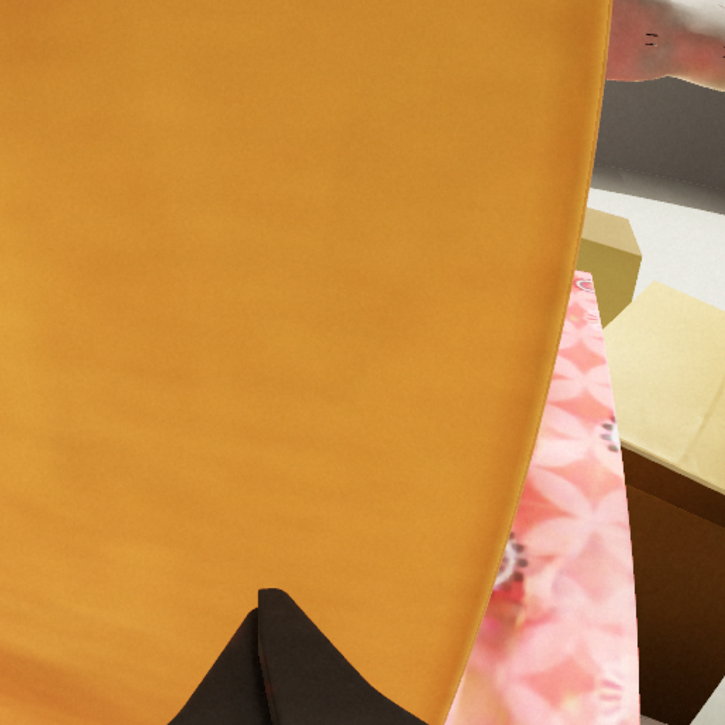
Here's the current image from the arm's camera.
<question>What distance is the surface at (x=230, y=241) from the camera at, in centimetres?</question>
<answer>Around 8.0 centimetres.</answer>
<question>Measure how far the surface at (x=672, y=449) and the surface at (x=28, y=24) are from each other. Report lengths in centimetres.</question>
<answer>Around 77.5 centimetres.</answer>
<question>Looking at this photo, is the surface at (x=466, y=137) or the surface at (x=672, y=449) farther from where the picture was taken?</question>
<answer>The surface at (x=672, y=449).</answer>
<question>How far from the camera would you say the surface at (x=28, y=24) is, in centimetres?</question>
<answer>Around 6.8 centimetres.</answer>
